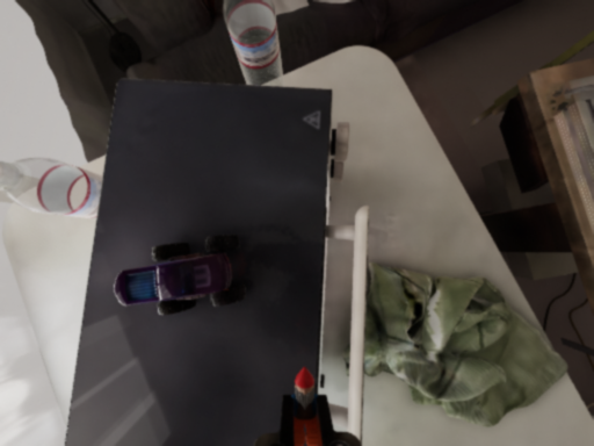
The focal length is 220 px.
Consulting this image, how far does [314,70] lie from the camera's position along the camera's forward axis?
427 millimetres

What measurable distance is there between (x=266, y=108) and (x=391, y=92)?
1.086 feet

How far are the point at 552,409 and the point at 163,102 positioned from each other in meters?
0.700

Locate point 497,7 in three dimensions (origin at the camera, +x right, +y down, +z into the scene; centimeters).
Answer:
(100.4, -107.9, 112.0)

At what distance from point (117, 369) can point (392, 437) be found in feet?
1.377

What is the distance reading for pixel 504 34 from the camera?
1239 millimetres

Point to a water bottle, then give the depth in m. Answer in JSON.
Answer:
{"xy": [48, 175], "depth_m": 0.240}

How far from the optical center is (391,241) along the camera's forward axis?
1.292 ft

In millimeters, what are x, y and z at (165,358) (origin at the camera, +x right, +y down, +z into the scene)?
(-109, 112, 184)

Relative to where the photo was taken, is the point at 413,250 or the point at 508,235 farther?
the point at 508,235

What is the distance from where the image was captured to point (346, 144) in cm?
23.0

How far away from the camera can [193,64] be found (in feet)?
2.546

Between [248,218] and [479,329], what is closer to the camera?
[248,218]

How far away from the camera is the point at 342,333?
38.0 centimetres

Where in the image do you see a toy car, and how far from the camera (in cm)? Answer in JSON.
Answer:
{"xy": [187, 273], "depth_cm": 14.5}

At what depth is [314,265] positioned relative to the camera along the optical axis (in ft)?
0.622

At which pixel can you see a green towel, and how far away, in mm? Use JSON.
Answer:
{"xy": [444, 342], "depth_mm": 340}

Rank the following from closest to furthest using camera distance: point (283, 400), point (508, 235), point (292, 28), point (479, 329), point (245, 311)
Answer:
point (283, 400) < point (245, 311) < point (479, 329) < point (508, 235) < point (292, 28)

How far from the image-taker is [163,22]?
0.701 metres

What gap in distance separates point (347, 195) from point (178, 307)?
31.8 centimetres
